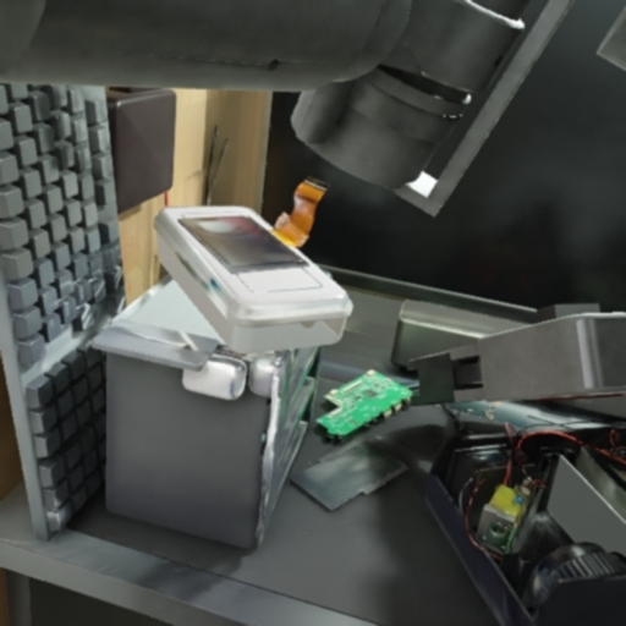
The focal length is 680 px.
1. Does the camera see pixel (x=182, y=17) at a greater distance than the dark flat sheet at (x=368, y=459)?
no
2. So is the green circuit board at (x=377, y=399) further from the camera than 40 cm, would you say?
yes
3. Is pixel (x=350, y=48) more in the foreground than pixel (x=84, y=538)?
yes
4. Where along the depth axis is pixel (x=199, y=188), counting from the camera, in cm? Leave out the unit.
76.9
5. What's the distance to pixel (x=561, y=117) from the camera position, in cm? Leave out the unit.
63.5
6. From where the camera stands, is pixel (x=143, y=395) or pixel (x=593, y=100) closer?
pixel (x=143, y=395)
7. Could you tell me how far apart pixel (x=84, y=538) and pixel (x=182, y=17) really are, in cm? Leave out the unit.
42.2
